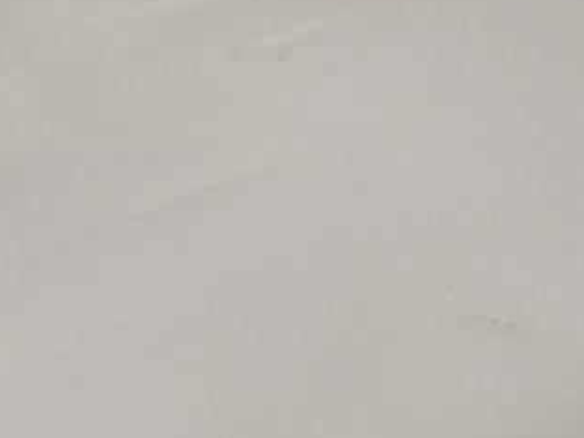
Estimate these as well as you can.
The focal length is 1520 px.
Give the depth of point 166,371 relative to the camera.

I'd say 13 inches.

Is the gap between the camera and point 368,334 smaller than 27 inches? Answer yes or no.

Yes

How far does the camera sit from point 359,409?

Roughly 13 inches from the viewpoint.

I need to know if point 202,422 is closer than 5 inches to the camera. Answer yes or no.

No

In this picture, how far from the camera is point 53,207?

I'd estimate 14 inches.

